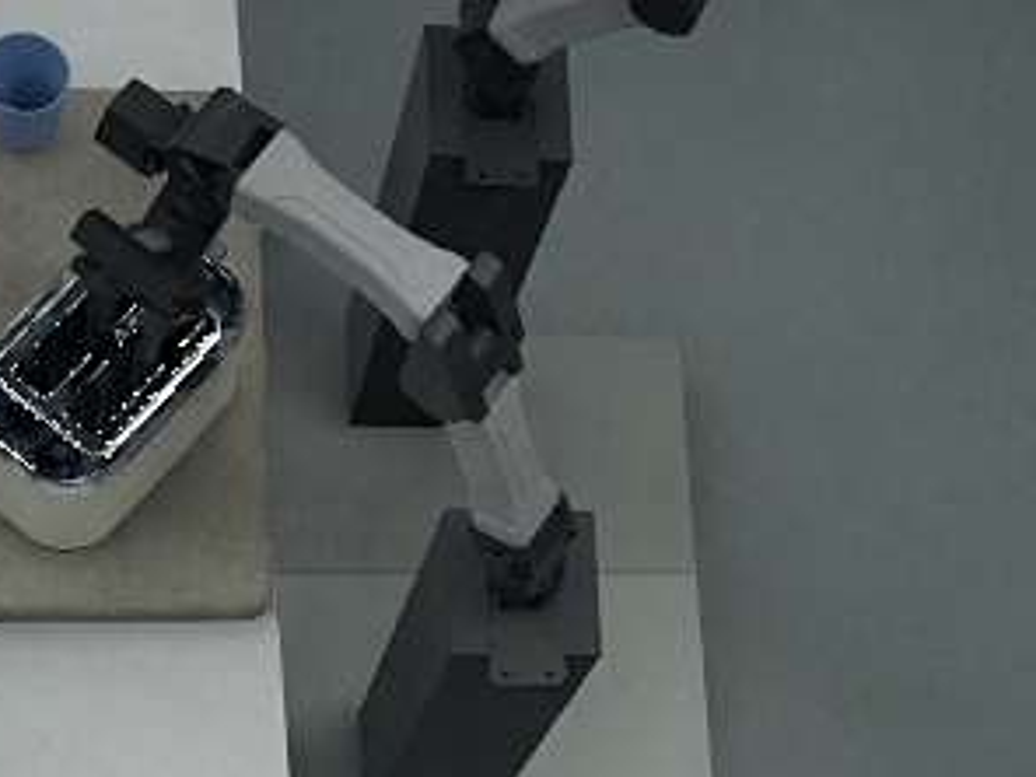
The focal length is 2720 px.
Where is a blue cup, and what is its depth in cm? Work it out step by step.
Location: (26, 120)
Edges: (24, 32), (24, 153)
Apparent size = 153 - 32 = 121 px
Physical size ≈ 11.1 cm
Distance from the camera = focal length · physical size / apparent size = 2720 · 11.1 / 121 = 249.5 cm
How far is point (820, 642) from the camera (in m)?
3.415
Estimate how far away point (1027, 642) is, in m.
3.478
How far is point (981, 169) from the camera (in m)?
3.668
